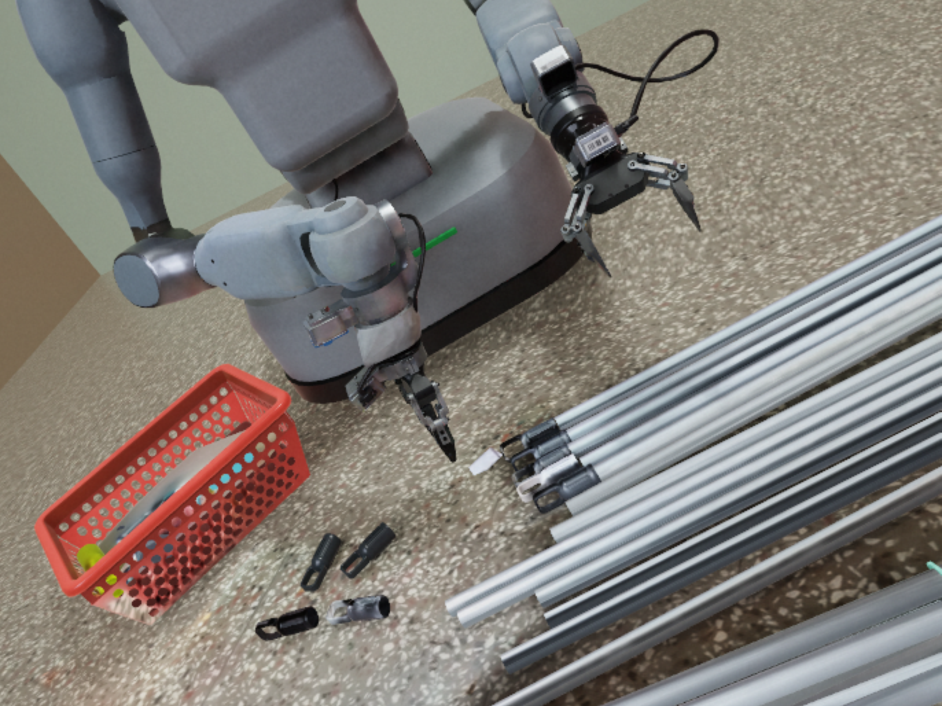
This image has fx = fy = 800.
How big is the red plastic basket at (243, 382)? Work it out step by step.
Physical size: about 40.3 cm
Opposite edges: (68, 595), (286, 391)
Size in pixels = sqrt((286 - 68)^2 + (595 - 391)^2) = 299 px
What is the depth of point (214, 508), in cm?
124.0
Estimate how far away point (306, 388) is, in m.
1.32
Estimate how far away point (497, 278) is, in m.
1.24
